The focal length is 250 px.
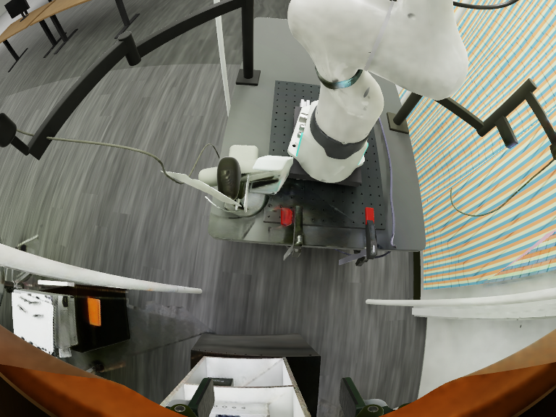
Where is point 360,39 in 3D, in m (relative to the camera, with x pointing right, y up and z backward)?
(0.097, 0.197, -0.233)

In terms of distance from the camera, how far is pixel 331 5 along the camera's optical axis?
8.53 inches

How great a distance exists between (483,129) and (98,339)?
1.817 metres

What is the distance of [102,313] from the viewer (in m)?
1.042

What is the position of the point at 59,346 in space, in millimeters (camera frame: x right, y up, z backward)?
(-1021, -643, -710)

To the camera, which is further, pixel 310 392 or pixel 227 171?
pixel 310 392

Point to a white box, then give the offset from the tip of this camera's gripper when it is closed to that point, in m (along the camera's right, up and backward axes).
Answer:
(216, 407), offset (-0.153, -0.370, -0.321)

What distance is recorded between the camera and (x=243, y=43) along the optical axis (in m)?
0.572

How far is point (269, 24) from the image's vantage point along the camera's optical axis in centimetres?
83.6

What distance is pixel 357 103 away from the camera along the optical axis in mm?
339

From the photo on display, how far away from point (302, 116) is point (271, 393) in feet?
2.261

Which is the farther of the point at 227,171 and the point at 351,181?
the point at 351,181

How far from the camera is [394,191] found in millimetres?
621

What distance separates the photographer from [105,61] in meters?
0.302

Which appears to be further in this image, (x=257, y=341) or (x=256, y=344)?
(x=257, y=341)

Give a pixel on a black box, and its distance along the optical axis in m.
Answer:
(93, 321), 0.917 m

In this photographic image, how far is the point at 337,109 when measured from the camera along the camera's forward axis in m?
0.358

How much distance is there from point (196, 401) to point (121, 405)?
13.6cm

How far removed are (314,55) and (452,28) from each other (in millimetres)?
187
